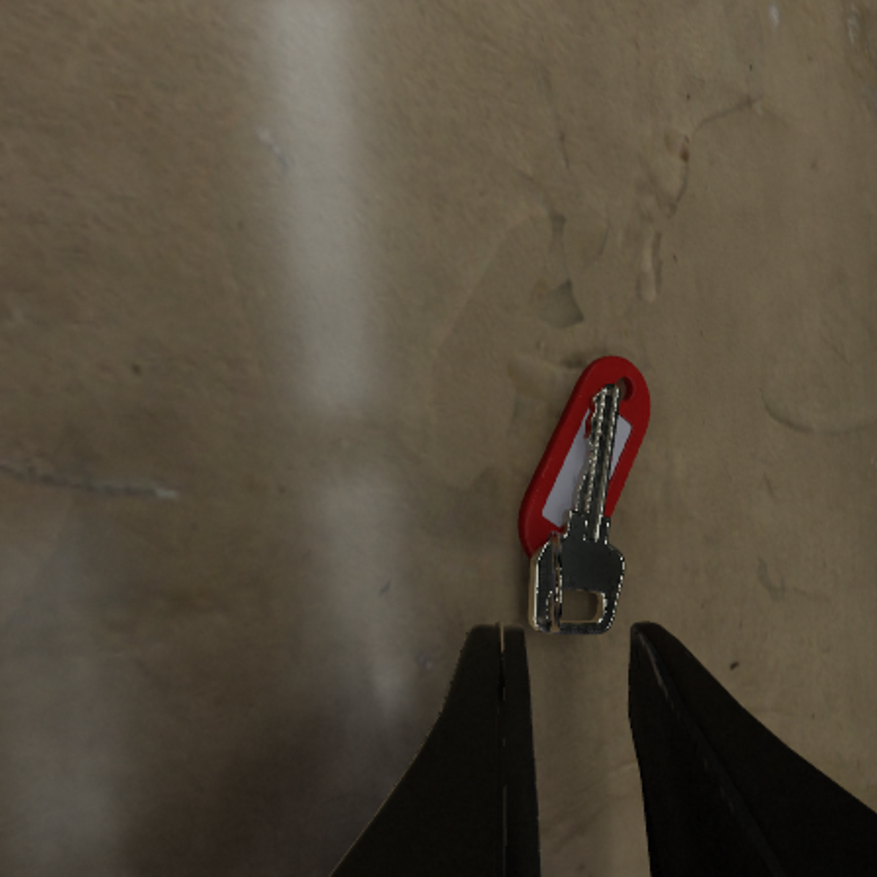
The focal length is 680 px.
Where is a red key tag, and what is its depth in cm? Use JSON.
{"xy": [600, 455], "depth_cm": 14.3}
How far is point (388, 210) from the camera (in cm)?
12.0
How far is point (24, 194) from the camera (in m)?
0.089
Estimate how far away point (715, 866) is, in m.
0.066
